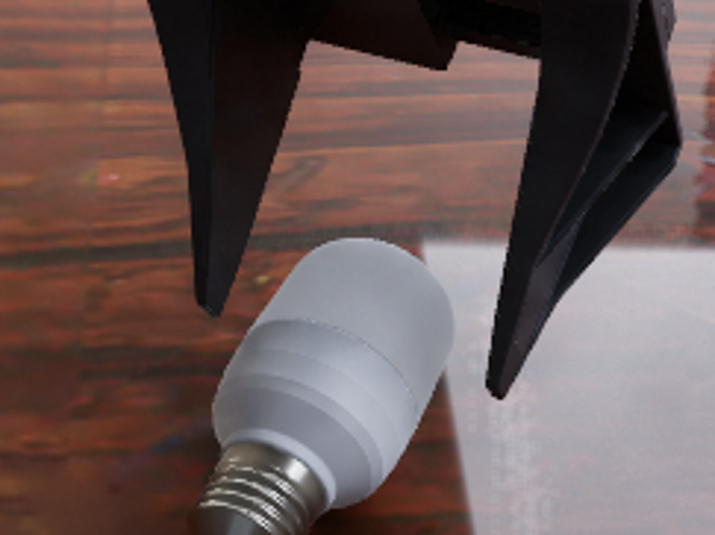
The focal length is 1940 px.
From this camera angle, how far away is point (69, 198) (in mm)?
604

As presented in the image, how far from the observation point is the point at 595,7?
398mm

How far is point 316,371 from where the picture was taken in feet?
1.483

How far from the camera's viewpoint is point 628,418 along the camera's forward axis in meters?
0.520

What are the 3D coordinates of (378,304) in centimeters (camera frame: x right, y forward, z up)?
(0.5, 46.7, -0.9)

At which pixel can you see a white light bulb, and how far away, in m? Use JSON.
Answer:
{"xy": [310, 421], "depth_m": 0.449}

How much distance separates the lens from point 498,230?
1.977 ft

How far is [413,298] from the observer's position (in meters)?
0.473

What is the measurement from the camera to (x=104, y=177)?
61.7cm

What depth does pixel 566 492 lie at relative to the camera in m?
0.491

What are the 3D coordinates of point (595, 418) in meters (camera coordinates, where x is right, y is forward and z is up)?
(0.064, 0.519, -0.041)
